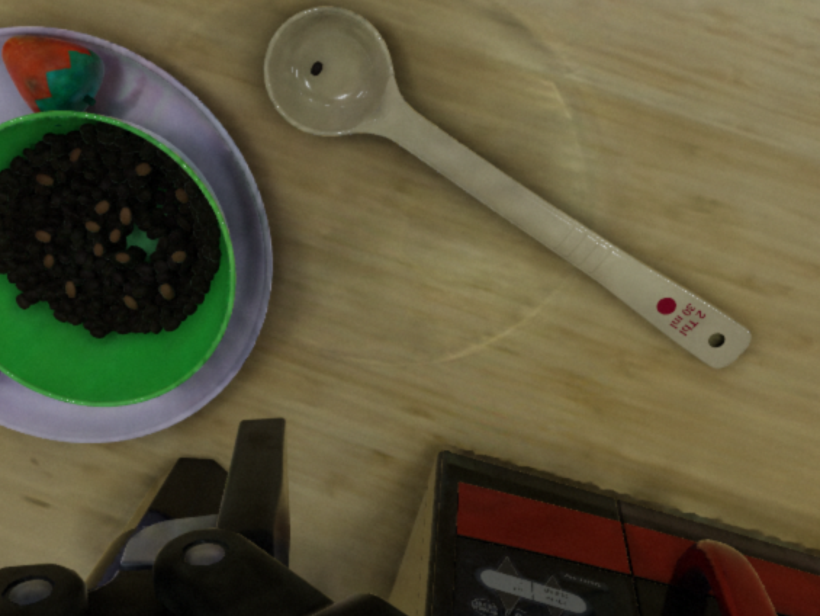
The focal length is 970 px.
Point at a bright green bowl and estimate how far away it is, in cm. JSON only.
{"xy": [5, 292], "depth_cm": 53.3}
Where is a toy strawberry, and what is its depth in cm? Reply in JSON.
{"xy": [42, 76], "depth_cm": 48.0}
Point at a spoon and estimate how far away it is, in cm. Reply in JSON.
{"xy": [327, 34], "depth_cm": 49.5}
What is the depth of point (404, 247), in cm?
52.9
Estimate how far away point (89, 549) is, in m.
0.627
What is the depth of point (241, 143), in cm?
52.4
